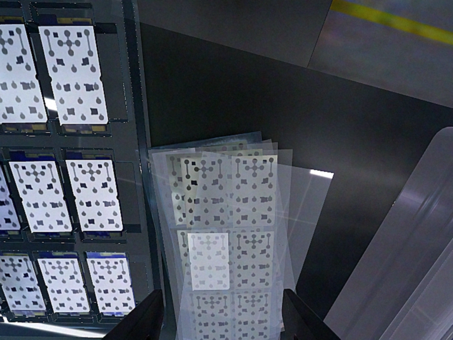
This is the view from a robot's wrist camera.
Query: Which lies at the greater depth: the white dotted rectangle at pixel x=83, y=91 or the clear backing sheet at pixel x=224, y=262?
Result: The clear backing sheet
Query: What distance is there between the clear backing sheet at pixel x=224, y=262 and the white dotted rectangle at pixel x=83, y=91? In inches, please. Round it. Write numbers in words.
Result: Eight inches
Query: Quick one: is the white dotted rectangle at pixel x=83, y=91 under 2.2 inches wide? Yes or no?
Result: Yes
